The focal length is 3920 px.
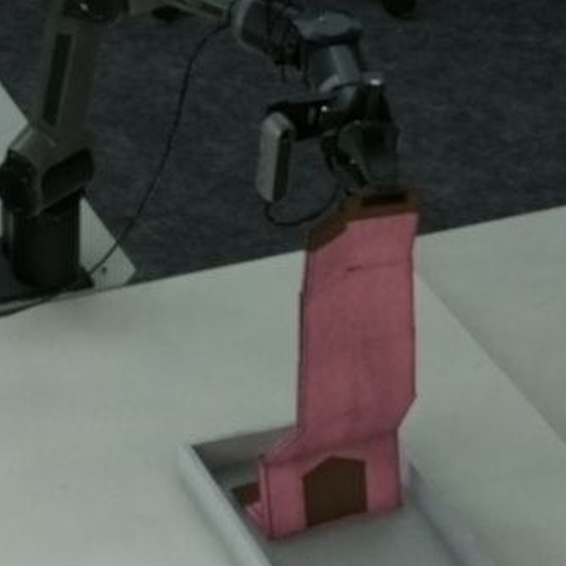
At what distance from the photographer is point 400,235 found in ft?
11.512

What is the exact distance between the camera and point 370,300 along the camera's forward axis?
11.626 feet

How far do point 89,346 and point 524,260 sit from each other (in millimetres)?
498

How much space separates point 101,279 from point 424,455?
0.445 meters

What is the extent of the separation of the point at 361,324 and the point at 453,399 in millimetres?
373

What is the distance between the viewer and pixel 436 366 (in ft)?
12.977

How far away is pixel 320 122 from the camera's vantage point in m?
3.519

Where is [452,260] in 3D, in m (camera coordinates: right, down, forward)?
(0.179, -0.023, 4.152)

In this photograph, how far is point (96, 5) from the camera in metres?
3.778

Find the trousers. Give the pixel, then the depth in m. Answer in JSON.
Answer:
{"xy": [378, 363], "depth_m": 3.592}

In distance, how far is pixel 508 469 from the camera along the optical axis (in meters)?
3.806

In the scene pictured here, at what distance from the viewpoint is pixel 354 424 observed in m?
3.645

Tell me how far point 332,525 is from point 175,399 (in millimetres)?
263

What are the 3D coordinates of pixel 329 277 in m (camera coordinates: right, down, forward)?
(0.041, -0.005, 3.503)

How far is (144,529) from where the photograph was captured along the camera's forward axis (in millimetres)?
3700
